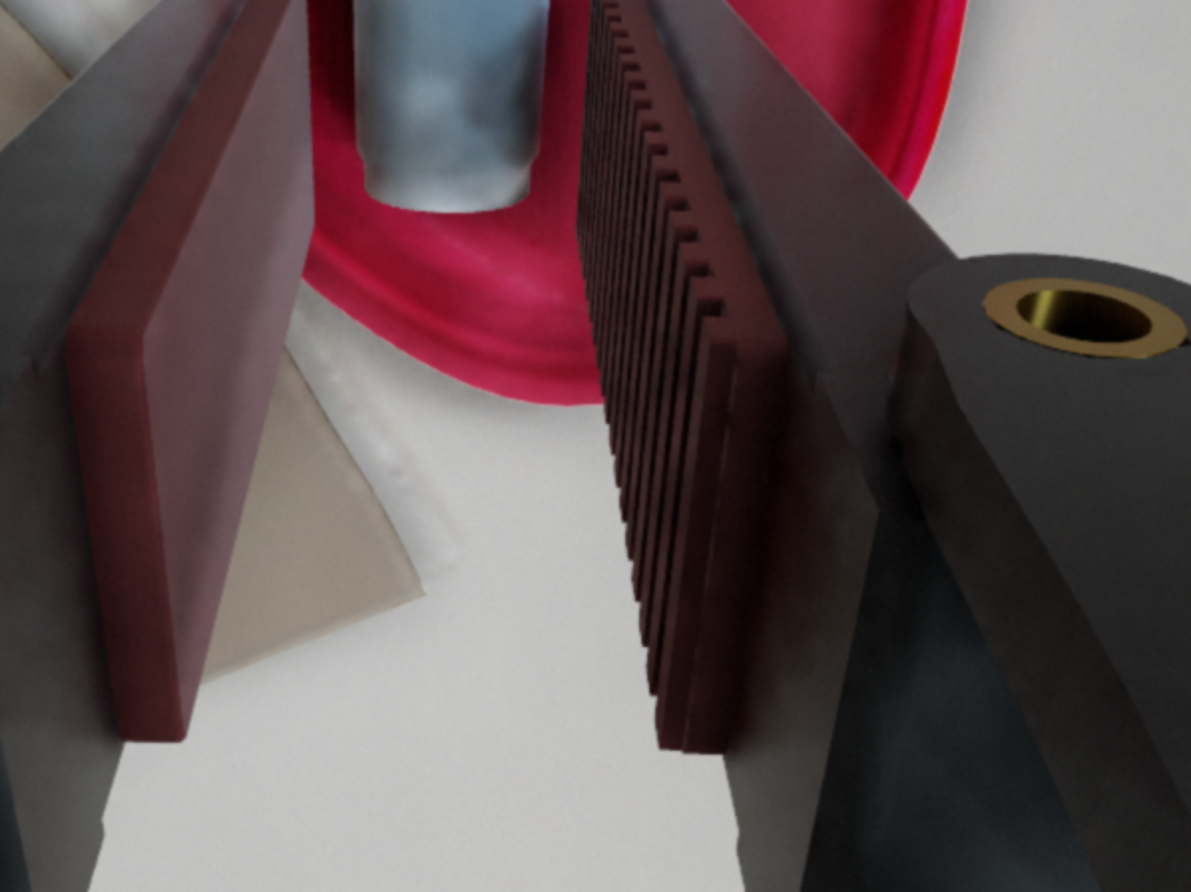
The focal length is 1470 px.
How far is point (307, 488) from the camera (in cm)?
15.3
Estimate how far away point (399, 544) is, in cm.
15.6
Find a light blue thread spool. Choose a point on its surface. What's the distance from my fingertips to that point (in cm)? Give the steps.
Where the fingertips would meet: at (445, 112), depth ≈ 11.9 cm
Light blue thread spool: at (455, 150), depth ≈ 11.8 cm
Ahead = object depth - fingertip depth = 11.8 - 11.9 = -0.1 cm
Right of the fingertips ≈ 0.1 cm
Down from the fingertips ≈ 0.3 cm
Total distance = √(ahead² + right² + down²) = √((-0.1)² + 0.1² + 0.3²) = 0.3 cm
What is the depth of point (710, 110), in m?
0.081
